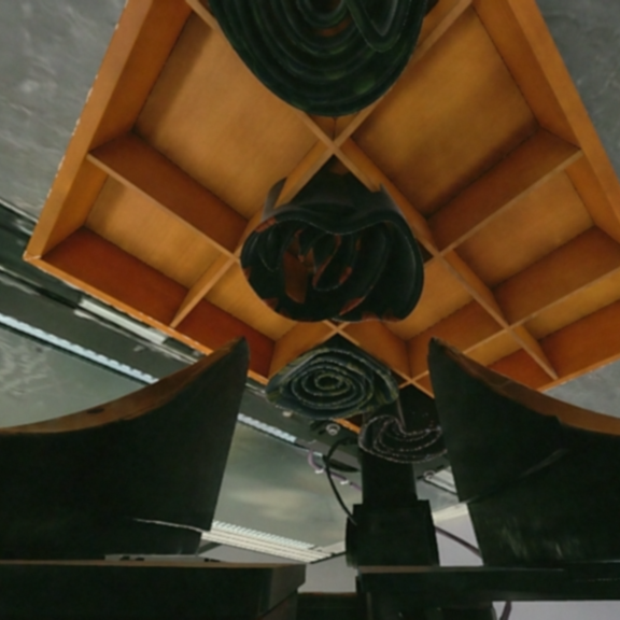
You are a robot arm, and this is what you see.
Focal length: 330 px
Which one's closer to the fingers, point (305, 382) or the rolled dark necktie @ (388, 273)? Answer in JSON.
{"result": "rolled dark necktie @ (388, 273)"}

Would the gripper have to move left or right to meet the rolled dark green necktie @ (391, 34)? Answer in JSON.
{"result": "right"}

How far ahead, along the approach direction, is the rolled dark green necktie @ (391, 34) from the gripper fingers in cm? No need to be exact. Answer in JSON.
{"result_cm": 6}

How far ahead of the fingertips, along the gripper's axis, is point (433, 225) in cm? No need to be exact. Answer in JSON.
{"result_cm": 10}

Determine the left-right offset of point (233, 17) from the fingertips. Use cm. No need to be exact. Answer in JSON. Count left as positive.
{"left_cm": 4}

